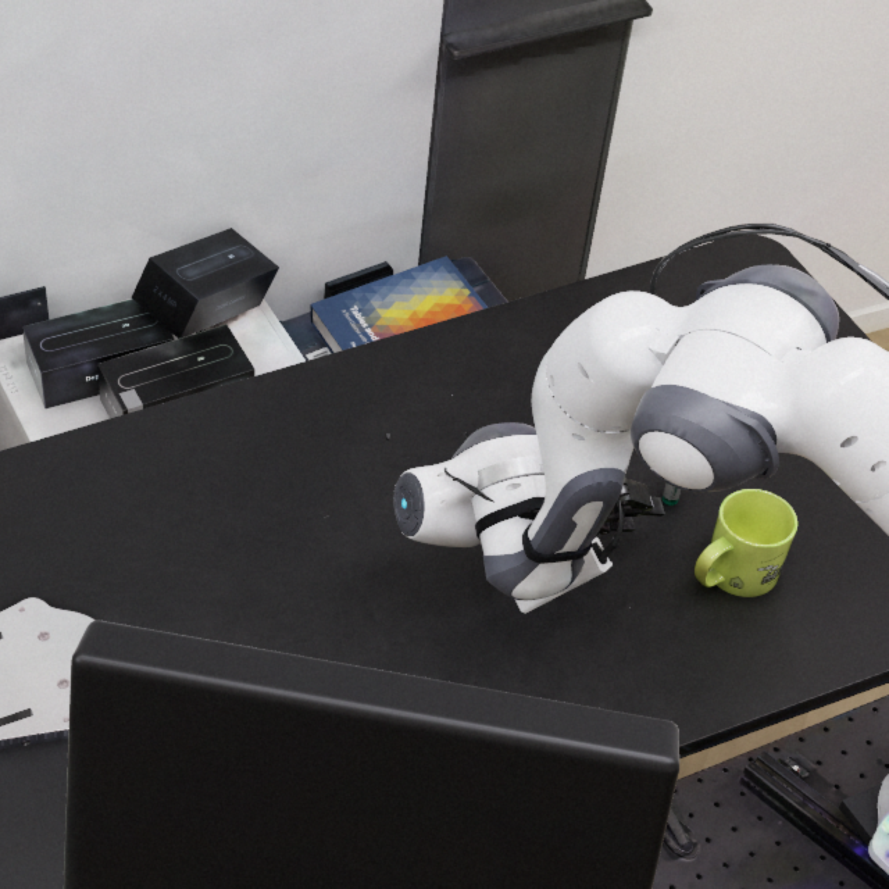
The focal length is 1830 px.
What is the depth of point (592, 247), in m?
3.063
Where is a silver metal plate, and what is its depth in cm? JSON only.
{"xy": [18, 645], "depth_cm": 207.7}
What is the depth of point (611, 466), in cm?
169.5
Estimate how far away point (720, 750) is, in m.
2.853
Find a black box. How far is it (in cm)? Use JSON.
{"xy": [193, 275], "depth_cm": 261.6}
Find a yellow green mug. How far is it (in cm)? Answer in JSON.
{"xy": [748, 549], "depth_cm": 205.7}
